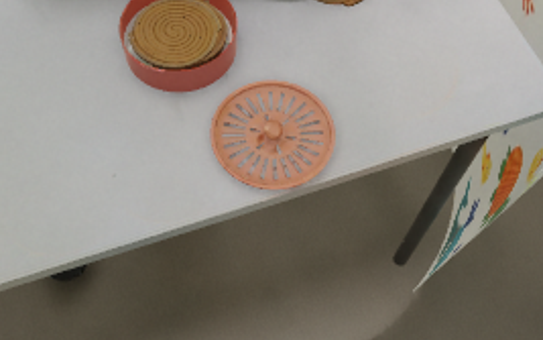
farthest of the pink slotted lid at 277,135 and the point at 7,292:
The point at 7,292.
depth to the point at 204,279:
1.5m.
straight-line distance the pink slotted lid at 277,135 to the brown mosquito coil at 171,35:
0.2m.
